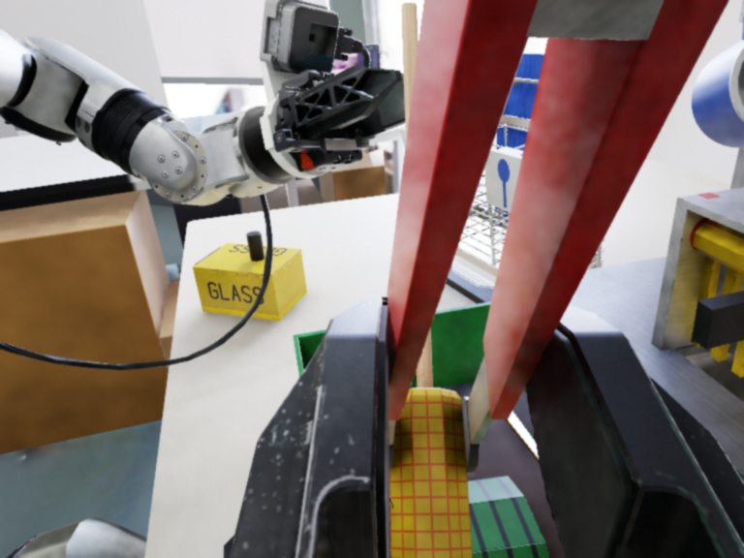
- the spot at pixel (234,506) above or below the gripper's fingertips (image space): Below.
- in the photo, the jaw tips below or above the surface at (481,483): Above.
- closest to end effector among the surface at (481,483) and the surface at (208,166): The surface at (481,483).
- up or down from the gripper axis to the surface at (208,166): Down.
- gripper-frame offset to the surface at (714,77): 137 mm right, 6 mm up, 179 mm forward.
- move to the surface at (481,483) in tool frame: 40 mm right, 182 mm down, 103 mm forward.
